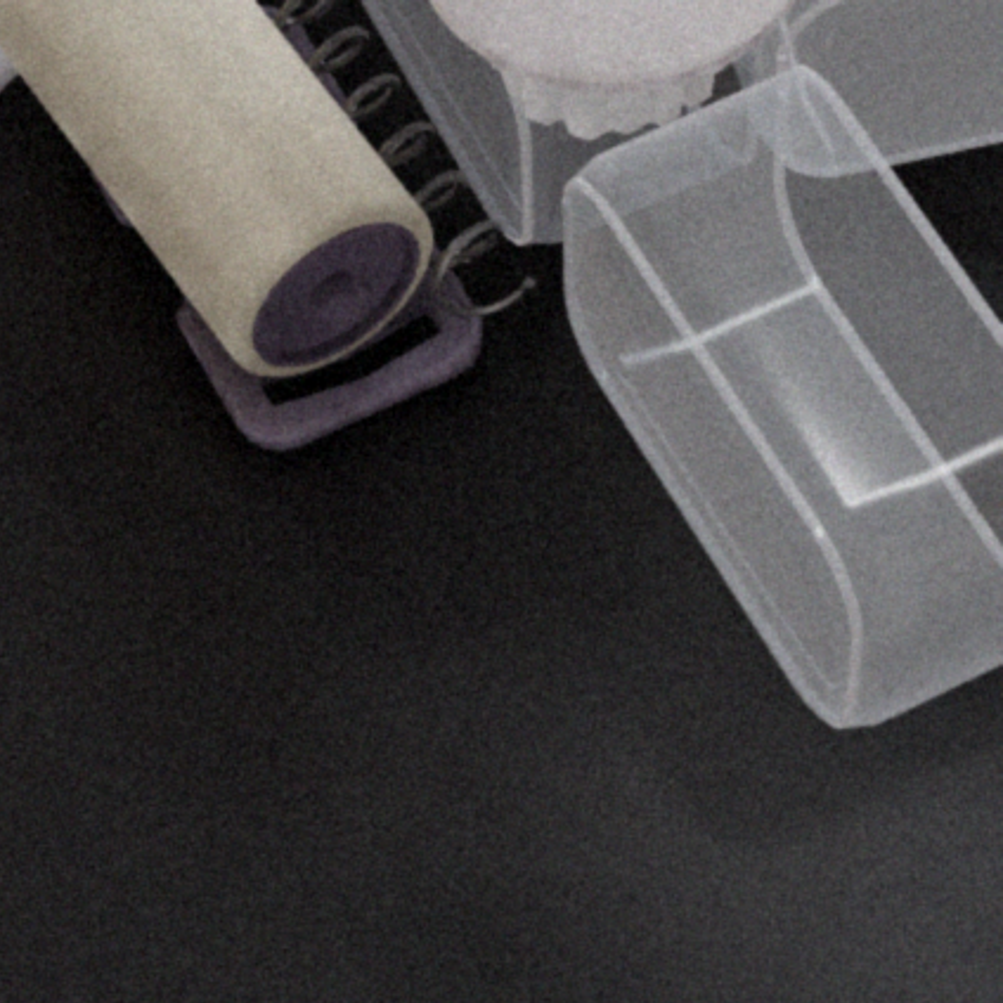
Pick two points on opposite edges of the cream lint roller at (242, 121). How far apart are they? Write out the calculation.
Physical span ≈ 2.9 cm
Edges: (123, 211), (309, 71)
Apparent span = √((309 − 123)² + (211 − 71)²) = 233 px
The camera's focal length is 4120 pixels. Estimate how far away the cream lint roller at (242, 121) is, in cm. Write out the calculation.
Distance = focal length × physical span ÷ apparent span = 4120 × 2.9 ÷ 233 = 51.3 cm
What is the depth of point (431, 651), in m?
0.51
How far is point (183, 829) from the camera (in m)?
0.50
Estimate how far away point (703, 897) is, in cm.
48.9
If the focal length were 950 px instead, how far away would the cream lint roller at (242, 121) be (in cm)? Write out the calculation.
Distance = focal length × physical span ÷ apparent span = 950 × 2.9 ÷ 233 = 11.8 cm
